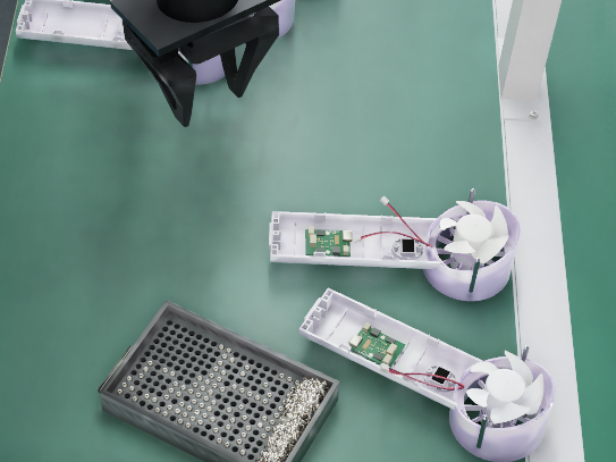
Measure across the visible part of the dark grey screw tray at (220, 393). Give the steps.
Actual size ~ 14.1 cm
Opposite edges: (127, 348), (312, 441)
Size in pixels = sqrt((312 - 127)**2 + (441 - 348)**2) = 207 px
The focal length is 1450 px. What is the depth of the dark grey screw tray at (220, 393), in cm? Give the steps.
Distance from the camera = focal length * actual size / size in pixels = 1450 * 14.1 / 207 = 98.8 cm
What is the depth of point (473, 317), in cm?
102.9
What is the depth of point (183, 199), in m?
1.090
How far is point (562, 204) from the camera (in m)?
1.097
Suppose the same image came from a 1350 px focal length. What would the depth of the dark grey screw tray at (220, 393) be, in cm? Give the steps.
Distance from the camera = focal length * actual size / size in pixels = 1350 * 14.1 / 207 = 92.0 cm
